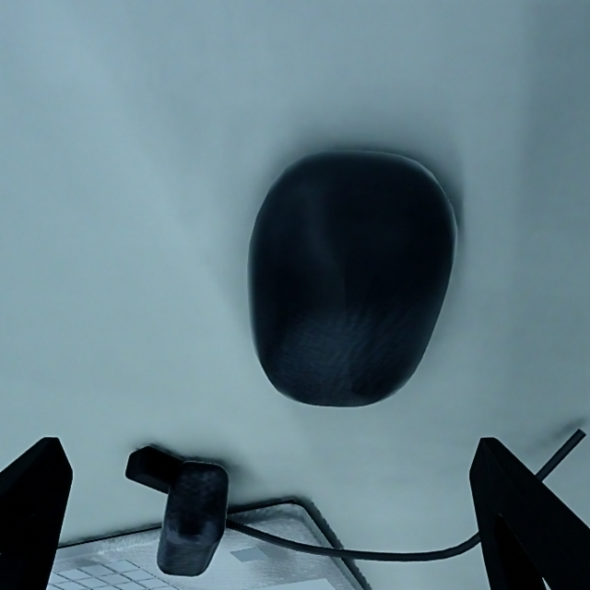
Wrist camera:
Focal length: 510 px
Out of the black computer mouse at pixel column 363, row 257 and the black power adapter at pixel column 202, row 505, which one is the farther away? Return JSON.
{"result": "black power adapter"}
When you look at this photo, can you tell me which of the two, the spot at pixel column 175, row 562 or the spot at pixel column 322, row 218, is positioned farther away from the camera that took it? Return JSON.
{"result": "spot at pixel column 175, row 562"}
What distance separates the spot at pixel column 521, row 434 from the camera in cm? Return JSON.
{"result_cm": 24.0}
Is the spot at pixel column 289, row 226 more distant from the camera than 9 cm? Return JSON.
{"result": true}
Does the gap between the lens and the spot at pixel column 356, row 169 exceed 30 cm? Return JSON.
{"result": false}
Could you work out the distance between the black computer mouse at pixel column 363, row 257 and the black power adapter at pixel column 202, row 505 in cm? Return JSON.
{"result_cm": 17.0}
